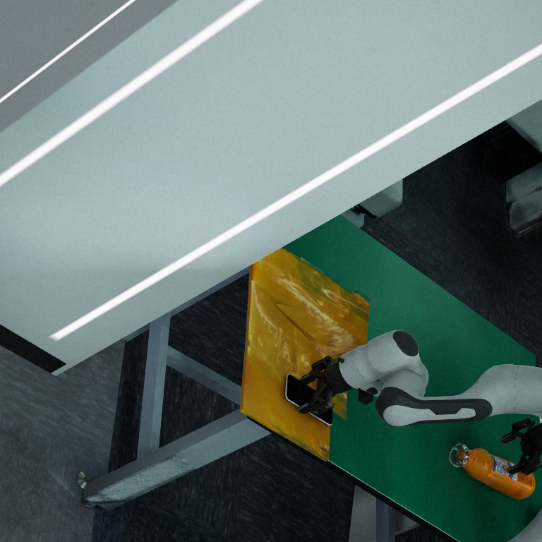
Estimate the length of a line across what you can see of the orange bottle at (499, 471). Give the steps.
Physical span ≈ 8.4 cm
Edges: (492, 487), (505, 460)
Span in the image = √((505 − 492)² + (487 − 460)²) = 30 px
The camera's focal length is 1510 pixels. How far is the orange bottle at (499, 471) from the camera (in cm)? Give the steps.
Distance from the camera = focal length × physical span ÷ span in the image = 1510 × 8.4 ÷ 30 = 422.8 cm
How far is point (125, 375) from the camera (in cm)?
435.8
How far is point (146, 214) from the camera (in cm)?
359.8
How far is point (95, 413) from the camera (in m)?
4.21
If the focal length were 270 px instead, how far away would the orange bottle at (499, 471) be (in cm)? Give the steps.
Distance from the camera = focal length × physical span ÷ span in the image = 270 × 8.4 ÷ 30 = 75.6 cm
